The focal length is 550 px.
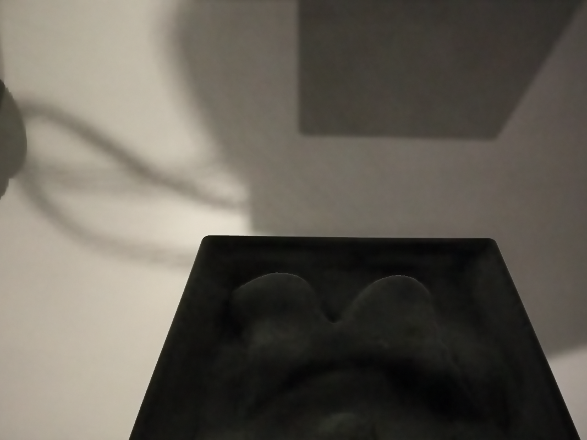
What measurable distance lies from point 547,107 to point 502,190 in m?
0.03

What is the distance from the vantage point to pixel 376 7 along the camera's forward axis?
13.6 cm

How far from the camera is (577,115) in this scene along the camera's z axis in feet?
0.49

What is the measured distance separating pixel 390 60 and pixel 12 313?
15.9cm

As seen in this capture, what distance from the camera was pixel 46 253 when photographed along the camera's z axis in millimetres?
187

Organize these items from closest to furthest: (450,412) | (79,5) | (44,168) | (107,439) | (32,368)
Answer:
(450,412) < (79,5) < (44,168) < (32,368) < (107,439)

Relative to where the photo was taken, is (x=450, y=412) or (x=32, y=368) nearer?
(x=450, y=412)

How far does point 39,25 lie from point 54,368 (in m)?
0.14

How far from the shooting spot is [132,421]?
23.7 centimetres

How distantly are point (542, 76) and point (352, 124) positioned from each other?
51mm

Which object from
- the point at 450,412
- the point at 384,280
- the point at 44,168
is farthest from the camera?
the point at 44,168

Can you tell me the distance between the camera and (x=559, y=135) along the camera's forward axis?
15.3 cm

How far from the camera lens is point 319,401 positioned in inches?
2.96

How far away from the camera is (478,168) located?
160 mm

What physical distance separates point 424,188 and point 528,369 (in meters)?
0.09

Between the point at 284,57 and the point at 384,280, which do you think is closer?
the point at 384,280

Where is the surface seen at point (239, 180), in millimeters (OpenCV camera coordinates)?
(-16, -12, 167)

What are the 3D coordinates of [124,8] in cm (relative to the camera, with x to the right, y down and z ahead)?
(-4.2, -5.3, 14.0)

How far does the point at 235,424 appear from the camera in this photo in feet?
0.24

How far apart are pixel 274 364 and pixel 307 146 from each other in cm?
9.1

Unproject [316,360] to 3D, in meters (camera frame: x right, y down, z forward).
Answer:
(0.003, 0.020, 0.080)

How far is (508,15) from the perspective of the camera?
0.14m

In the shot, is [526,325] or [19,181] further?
[19,181]
